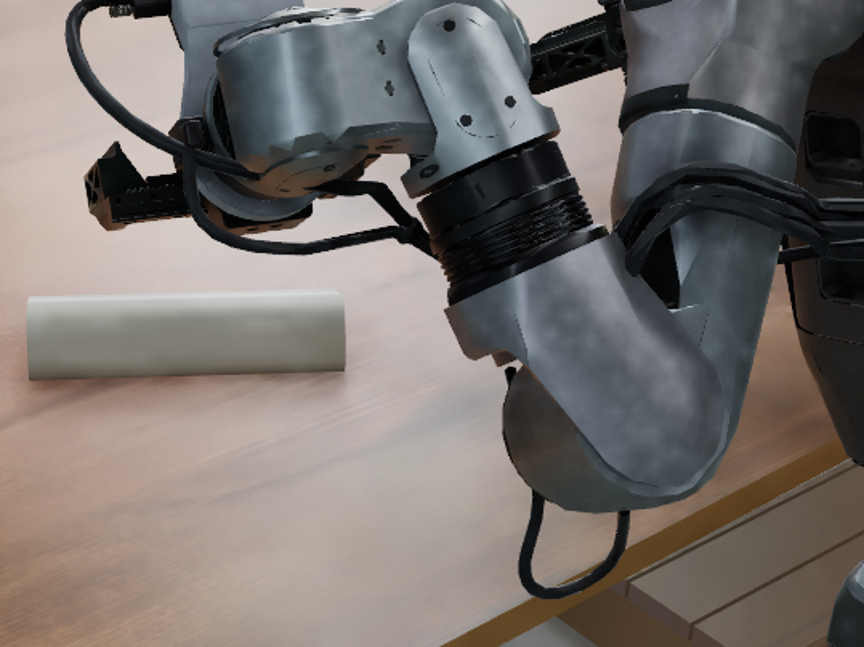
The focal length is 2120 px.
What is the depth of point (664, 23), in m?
0.79
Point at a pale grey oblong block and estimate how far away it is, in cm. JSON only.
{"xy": [242, 324], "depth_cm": 110.7}
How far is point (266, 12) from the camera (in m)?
0.81
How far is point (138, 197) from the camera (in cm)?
82.0
